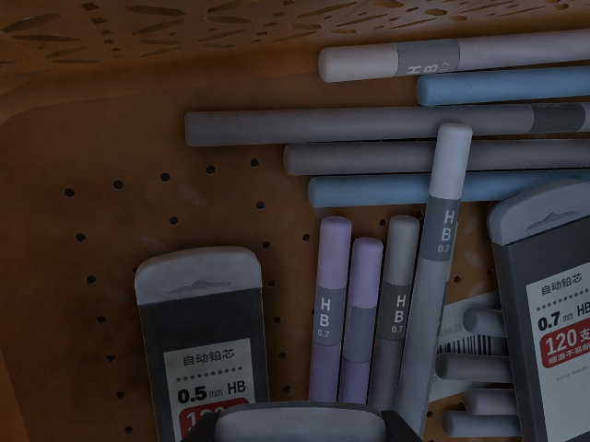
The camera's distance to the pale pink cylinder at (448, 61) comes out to 13.9 cm.
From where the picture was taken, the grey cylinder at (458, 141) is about 13.6 cm away.
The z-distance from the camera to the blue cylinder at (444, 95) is 14.1 cm.
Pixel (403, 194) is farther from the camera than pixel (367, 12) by 4.5 cm.
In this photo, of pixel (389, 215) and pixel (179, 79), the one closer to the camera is pixel (179, 79).
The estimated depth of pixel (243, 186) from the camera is 14.2 cm.
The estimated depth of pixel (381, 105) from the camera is 14.6 cm.
